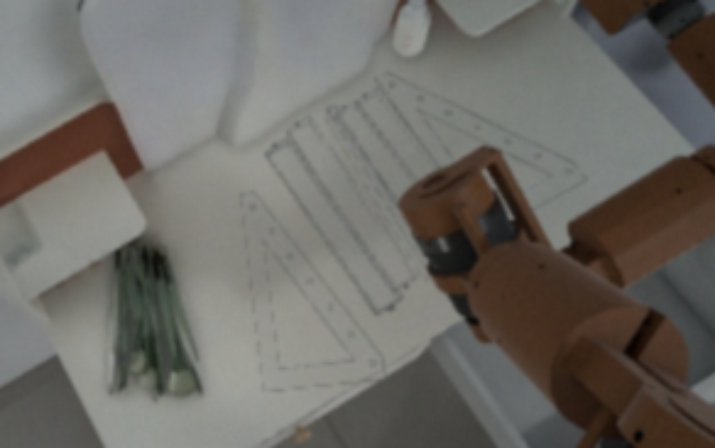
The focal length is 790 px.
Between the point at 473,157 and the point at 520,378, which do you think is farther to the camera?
the point at 520,378

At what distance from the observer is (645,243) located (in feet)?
2.332

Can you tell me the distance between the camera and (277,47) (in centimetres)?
88.6

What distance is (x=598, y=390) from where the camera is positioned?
46.3 cm

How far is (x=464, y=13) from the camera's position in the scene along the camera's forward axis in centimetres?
99.5

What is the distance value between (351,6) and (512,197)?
0.384m

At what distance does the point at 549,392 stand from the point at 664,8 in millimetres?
460

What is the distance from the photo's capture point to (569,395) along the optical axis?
0.497 m

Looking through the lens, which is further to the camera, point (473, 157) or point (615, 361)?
point (473, 157)

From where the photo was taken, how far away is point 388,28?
1.098m

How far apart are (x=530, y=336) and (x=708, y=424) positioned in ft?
0.449

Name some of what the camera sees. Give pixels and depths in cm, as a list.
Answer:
- white shelf [101, 214]: 87.7 cm
- clear triangular panel [348, 336]: 95.2 cm
- clear long bar [397, 138]: 104.5 cm
- green utensil [179, 373]: 90.2 cm
- white bottle [410, 37]: 104.4 cm
- white arched panel [179, 28]: 78.3 cm

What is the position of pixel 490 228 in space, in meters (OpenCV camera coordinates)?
(0.103, 0.004, 0.672)

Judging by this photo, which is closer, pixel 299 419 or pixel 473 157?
pixel 473 157

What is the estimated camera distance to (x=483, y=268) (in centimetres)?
61.7

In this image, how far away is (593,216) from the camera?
0.728 metres

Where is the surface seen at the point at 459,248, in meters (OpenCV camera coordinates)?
(0.079, 0.020, 0.672)

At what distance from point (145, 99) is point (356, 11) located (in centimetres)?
29.1
